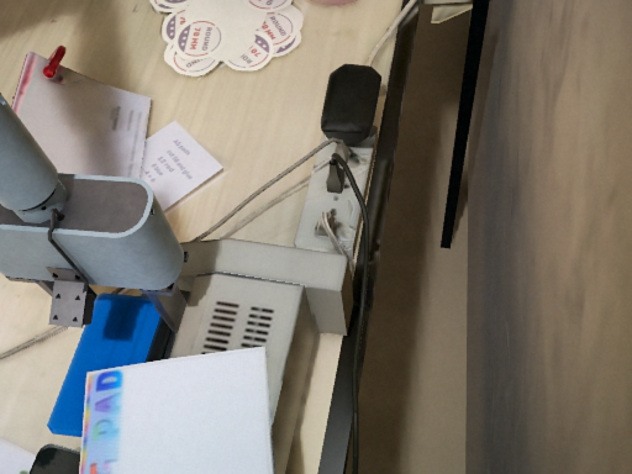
Q1. Is the camera more than 2000 mm away from the round sticker located at column 190, row 40? (Y/N)
A1. N

Q2. Depth estimate for the spot at column 477, row 138, please.
A2. 1432 mm

Q3. What's the spatial distance between the round sticker located at column 190, row 40 and the black adapter plug located at column 341, row 122?
A3. 282 mm

Q4. Let me know the depth of the white note sheet located at column 168, row 179.
A4. 786 mm

Q5. What's the depth to the black adapter plug located at column 341, row 122?
A5. 732 mm

Q6. How far is the white note sheet located at column 168, row 179 away from the spot at column 309, row 137?
A6. 172 mm

Q7. From the viewpoint of this shot, is the spot at column 21, row 409 under 340 mm away? (Y/N)
A7. N

Q8. Next, the distance between the spot at column 477, row 138 and the spot at column 333, row 112.
A8. 766 mm

